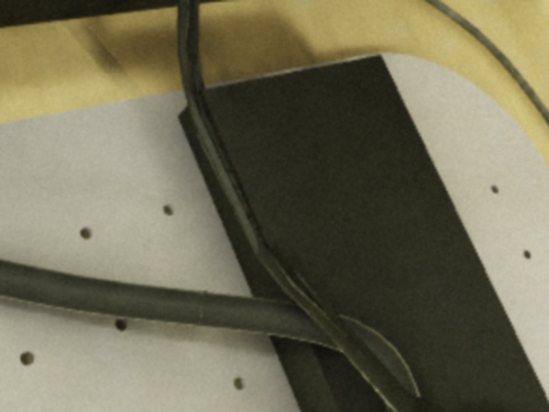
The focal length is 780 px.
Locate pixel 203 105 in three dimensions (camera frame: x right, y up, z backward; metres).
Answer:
(-0.030, 0.042, -0.323)

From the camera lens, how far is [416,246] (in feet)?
1.151

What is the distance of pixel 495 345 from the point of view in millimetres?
353

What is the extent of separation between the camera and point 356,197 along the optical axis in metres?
0.343

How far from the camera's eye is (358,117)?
36.1 cm

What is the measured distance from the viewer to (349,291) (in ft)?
1.061

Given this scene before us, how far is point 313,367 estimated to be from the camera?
1.008 feet

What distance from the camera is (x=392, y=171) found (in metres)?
0.360

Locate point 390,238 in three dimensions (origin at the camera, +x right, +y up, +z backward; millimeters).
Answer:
(50, -14, -345)

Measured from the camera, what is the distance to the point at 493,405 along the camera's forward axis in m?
0.340

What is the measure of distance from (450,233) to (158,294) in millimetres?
151

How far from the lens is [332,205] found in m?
0.335

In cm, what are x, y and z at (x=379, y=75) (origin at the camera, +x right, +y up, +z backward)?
(5.0, 6.2, -37.8)
